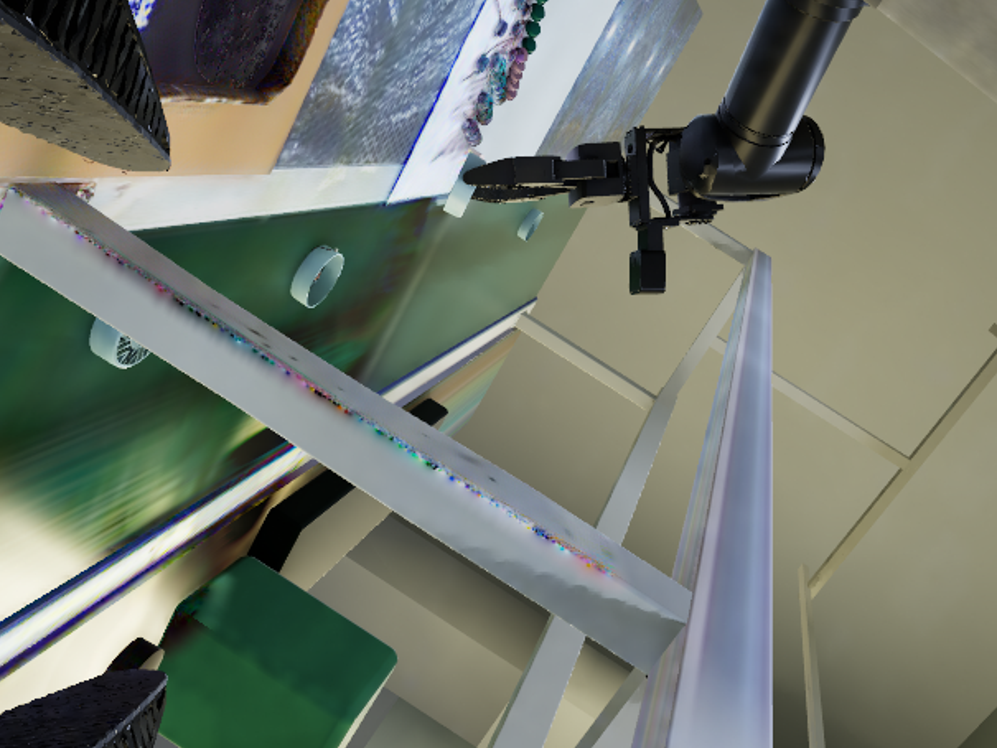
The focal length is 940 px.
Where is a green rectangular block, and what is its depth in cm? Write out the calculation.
Location: (269, 694)
Edges: (169, 620), (349, 739)
Apparent size = sqrt((349 - 169)**2 + (739 - 620)**2) = 216 px
Real size ~ 27.4 cm
Depth = focal length * real size / apparent size = 940 * 27.4 / 216 = 119.2 cm
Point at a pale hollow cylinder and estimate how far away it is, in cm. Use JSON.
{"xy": [327, 271], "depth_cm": 101.7}
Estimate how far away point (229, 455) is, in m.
1.106
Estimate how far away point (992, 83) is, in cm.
34.4
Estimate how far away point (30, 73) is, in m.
0.132
